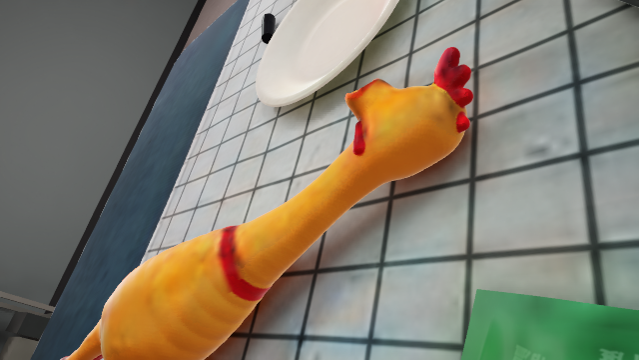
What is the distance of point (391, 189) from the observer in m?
0.233

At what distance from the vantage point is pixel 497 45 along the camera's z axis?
0.230 metres

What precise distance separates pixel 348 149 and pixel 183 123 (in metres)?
0.420

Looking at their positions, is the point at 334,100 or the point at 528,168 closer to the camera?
the point at 528,168

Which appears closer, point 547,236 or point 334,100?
point 547,236

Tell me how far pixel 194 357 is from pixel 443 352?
0.144 m

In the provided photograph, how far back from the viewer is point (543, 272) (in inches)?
6.15

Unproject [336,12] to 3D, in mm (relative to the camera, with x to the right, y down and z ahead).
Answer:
(16, -156, 392)

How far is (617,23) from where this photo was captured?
0.185 m

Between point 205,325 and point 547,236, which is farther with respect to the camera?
point 205,325

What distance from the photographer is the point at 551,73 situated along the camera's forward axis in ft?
0.644

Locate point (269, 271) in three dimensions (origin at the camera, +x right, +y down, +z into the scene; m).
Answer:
(-0.027, 0.050, 0.229)

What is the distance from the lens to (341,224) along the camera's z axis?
0.248m

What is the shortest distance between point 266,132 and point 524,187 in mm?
247

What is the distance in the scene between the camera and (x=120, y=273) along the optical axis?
1.533 feet

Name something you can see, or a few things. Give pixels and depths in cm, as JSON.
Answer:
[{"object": "orange rubber chicken", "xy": [184, 307], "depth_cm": 22.6}, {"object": "white plate", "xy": [288, 63], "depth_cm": 40.6}]

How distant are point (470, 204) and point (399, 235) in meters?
0.039

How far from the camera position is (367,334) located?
0.648 feet
